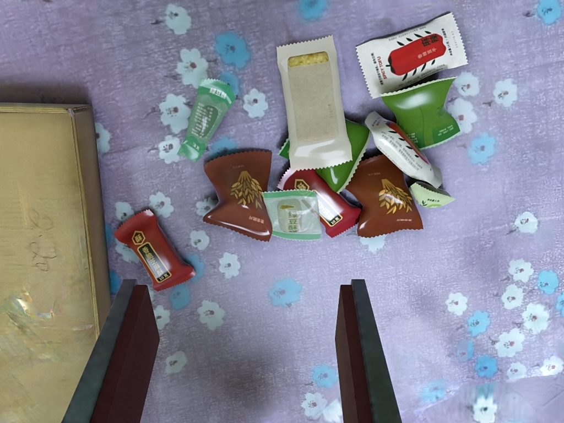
<question>Would you say the spot at pixel [381, 241] lies more than 20 centimeters from where the camera is?</question>
<answer>Yep</answer>
<question>Estimate the distance between the camera and the green packet near [426, 107].</question>
<answer>Around 35.1 centimeters.</answer>
<question>Is the spot at pixel [58, 88] in front of the spot at pixel [218, 369], as seen from the camera?</question>
<answer>Yep</answer>
<question>Which sits in front relative to the camera, the spot at pixel [225, 261] or the beige packet near [301, 88]?</question>
<answer>Pretty sure it's the beige packet near [301, 88].</answer>
